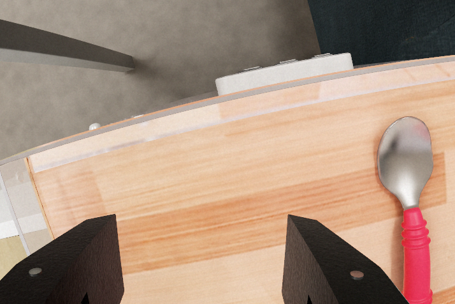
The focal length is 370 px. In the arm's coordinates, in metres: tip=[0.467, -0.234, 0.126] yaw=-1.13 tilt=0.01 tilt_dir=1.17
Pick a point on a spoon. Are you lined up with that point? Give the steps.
Spoon: pixel (410, 174)
Spot straight below the gripper: (210, 176)
Offset right in the image ≈ 0.113 m
Offset up in the image ≈ 0.003 m
Image right, in the arm's axes = (cos(yaw), sin(yaw)) = (cos(-1.13), sin(-1.13)) = (0.427, -0.904)
Image up, in the arm's axes = (-sin(yaw), cos(yaw)) = (0.904, 0.427)
Move = offset right · image right + offset up · image up = 0.113 · (0.427, -0.904) + 0.003 · (0.904, 0.427) = (0.051, -0.101) m
Target = tip + move = (0.467, -0.234) + (0.051, -0.101) = (0.518, -0.335) m
Length of the move = √(0.051² + (-0.101)²) = 0.113 m
Lined up (within 0.02 m)? 0.113 ≥ 0.02, so no
